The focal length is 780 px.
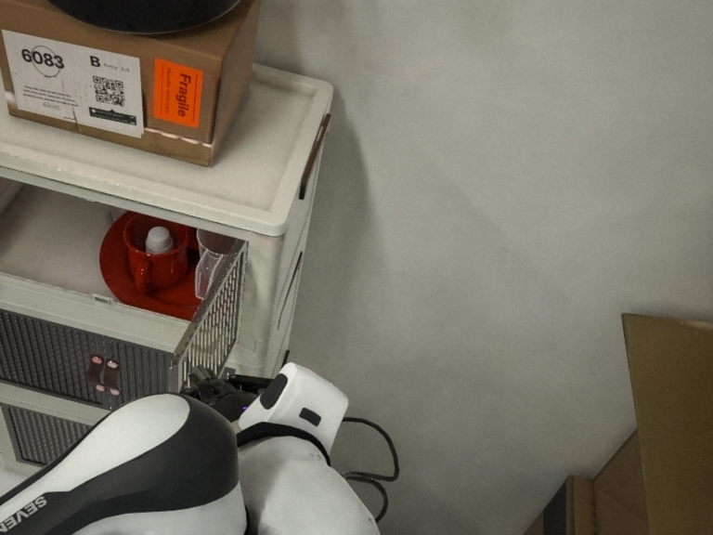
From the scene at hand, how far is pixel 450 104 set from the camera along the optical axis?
3.592 feet

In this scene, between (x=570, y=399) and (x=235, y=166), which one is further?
(x=570, y=399)

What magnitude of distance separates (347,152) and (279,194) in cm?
30.1

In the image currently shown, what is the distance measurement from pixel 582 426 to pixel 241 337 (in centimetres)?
84.7

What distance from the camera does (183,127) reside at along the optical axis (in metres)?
0.897

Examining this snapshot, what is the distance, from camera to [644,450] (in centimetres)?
108.5

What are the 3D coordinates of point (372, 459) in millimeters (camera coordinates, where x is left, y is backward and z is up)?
(-38, -1819, -450)

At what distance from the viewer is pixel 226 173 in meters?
0.939

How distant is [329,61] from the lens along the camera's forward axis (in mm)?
1081

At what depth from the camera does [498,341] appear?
1.438 meters

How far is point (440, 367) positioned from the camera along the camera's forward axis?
152.5 cm

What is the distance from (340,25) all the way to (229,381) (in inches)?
20.73

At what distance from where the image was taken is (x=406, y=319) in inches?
56.79

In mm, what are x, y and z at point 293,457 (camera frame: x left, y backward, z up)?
(47, -579, -142)

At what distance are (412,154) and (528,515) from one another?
1095 millimetres

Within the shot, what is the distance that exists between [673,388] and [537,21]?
1.898 feet

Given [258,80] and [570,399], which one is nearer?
[258,80]

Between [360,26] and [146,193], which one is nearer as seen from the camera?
[146,193]

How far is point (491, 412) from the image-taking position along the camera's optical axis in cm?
160.2

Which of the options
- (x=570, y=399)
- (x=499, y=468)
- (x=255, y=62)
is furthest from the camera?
(x=499, y=468)

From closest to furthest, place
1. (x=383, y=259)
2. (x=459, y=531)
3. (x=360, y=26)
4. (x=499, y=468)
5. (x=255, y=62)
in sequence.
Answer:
1. (x=360, y=26)
2. (x=255, y=62)
3. (x=383, y=259)
4. (x=499, y=468)
5. (x=459, y=531)

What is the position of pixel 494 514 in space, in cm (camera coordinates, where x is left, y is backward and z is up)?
(-33.7, -189.7, -60.3)

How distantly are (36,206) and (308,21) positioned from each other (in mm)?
523
